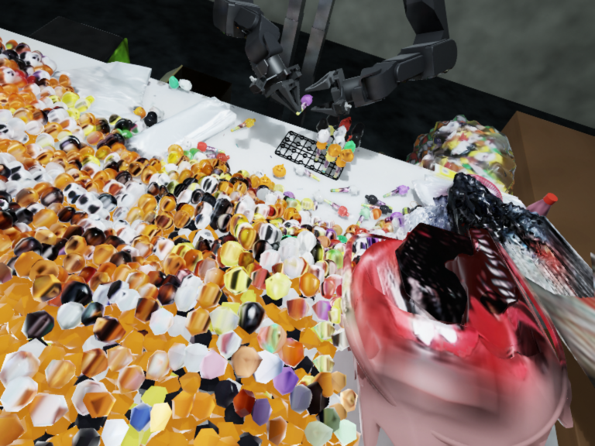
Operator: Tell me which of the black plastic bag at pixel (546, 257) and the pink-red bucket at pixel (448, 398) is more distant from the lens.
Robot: For the black plastic bag at pixel (546, 257) versus the pink-red bucket at pixel (448, 398), the deeper object is the black plastic bag.
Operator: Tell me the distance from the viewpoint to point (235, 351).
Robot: The range from the camera to point (235, 351) is 62.8 centimeters.
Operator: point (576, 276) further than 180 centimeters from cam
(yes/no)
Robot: no
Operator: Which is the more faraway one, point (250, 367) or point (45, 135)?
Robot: Of point (250, 367) and point (45, 135), the one with the larger depth is point (45, 135).
